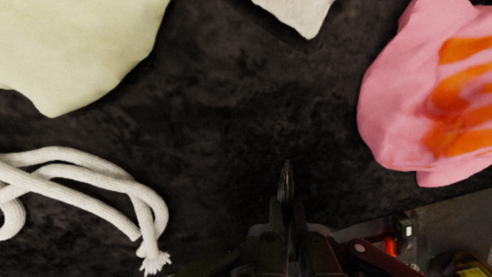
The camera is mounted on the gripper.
By how much should the gripper move forward to bring its tips level with the white rope @ (1, 168)?
1.2 in forward.
Is the white rope @ (1, 168) left or right of the robot hand?
That's left.
wrist view, how much up or down to line the jaws with the white rope @ (1, 168)?
Around 0.8 in up, I think.
